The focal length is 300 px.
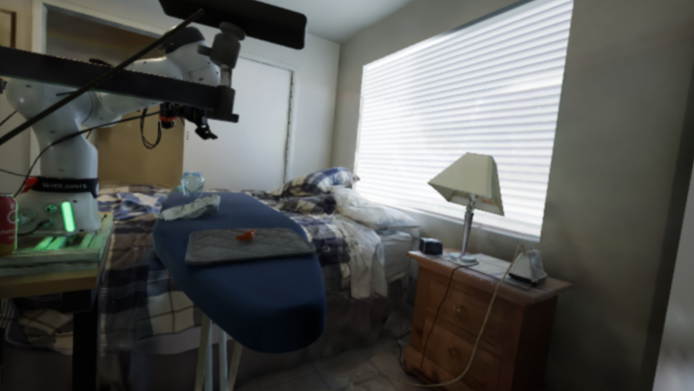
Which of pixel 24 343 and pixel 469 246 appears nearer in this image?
pixel 24 343

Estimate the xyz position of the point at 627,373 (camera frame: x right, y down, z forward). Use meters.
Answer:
(1.150, 0.730, 1.213)

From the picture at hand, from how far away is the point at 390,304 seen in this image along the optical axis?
1.935 metres

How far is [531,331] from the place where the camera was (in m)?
1.244

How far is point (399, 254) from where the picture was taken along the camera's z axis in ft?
6.335

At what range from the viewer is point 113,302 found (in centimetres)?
117.7

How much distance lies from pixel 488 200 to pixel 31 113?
5.495 ft

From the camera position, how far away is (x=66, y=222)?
2.570ft

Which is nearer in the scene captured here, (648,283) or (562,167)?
(648,283)

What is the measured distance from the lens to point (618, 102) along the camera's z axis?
126.1cm

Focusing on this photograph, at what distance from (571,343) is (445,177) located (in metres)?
0.966

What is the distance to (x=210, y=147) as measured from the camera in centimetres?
286.2

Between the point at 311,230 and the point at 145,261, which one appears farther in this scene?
the point at 311,230

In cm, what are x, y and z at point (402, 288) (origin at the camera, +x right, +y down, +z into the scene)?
(36.6, 60.7, 196.9)

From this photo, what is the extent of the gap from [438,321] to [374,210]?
76.4 cm

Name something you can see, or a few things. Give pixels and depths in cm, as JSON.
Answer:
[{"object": "white pillow", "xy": [373, 218], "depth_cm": 187.6}, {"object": "white clothes iron", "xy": [524, 265], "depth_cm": 122.8}, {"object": "plaid pillow", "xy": [320, 183], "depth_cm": 264.7}, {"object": "white towel", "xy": [208, 209], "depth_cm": 84.2}, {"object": "table lamp", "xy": [455, 184], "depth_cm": 139.0}]

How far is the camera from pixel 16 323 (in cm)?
101.1

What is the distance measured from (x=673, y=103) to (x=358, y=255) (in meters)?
1.482
